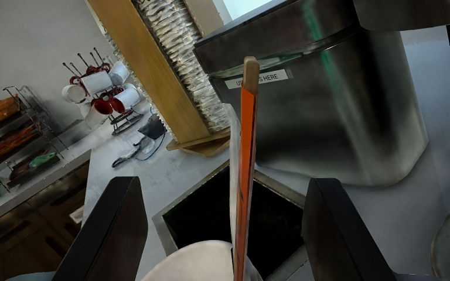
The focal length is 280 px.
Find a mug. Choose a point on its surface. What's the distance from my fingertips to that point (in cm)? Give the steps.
Where the fingertips would meet: pixel (226, 195), depth ≈ 8.0 cm
Mug: pixel (94, 121), depth ≈ 128.7 cm
Forward = object depth - fingertip depth = 128.7 - 8.0 = 120.7 cm
Right of the fingertips ≈ -60.2 cm
Down from the fingertips ≈ -10.4 cm
Straight-line distance = √(forward² + right² + down²) = √(120.7² + (-60.2)² + (-10.4)²) = 135.3 cm
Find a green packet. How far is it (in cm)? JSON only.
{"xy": [38, 160], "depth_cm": 157.3}
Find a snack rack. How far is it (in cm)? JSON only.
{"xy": [11, 107], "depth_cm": 152.0}
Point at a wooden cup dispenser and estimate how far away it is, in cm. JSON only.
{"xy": [187, 126], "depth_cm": 61.4}
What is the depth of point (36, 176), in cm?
155.8
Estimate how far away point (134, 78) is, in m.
0.618
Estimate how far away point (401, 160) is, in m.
0.289
